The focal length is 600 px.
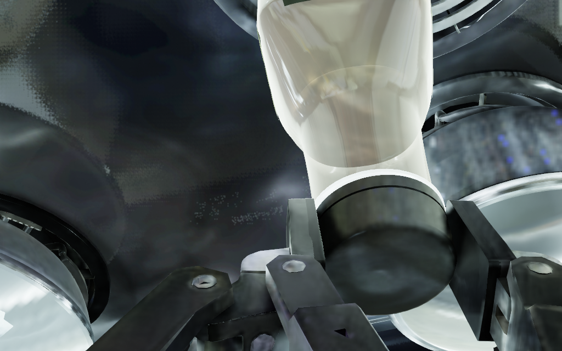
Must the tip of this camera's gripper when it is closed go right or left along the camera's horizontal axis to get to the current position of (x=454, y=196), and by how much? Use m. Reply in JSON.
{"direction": "right", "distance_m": 0.081}

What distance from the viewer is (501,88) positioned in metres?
0.413

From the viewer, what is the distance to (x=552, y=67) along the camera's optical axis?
409 mm

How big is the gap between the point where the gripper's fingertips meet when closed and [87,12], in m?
0.279

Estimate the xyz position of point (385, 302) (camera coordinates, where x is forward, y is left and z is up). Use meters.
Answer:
(0.166, -0.029, -0.035)

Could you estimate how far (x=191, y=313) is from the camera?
108mm

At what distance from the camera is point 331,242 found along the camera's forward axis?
152mm

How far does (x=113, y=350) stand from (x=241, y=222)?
1.350ft

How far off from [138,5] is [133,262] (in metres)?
0.254

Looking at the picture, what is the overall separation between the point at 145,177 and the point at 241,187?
0.248ft

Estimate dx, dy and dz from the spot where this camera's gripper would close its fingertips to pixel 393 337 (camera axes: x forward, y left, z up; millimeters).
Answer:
(411, -82, -142)

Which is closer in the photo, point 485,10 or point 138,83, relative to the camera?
point 485,10

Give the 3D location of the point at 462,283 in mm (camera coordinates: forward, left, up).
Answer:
(152, -46, -27)

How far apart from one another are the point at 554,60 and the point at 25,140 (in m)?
0.380

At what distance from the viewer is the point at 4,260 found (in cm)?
42.2

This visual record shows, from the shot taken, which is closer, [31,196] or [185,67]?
[185,67]

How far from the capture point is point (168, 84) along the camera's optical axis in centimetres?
41.4

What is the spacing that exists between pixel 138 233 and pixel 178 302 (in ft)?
1.373

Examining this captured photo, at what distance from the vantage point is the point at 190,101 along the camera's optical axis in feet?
1.389

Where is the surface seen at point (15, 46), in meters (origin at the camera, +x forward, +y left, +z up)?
(0.392, 0.174, 0.084)

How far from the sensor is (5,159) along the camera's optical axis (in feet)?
1.501

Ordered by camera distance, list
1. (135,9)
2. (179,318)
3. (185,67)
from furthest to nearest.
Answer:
(185,67)
(135,9)
(179,318)

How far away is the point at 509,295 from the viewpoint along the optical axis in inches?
4.96

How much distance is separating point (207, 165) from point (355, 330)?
37.6 centimetres

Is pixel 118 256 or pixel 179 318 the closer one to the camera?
pixel 179 318

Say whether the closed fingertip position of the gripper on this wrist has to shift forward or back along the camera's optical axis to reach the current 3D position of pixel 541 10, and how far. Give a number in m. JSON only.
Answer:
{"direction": "forward", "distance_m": 0.208}

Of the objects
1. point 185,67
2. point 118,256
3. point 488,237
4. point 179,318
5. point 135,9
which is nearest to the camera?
point 179,318
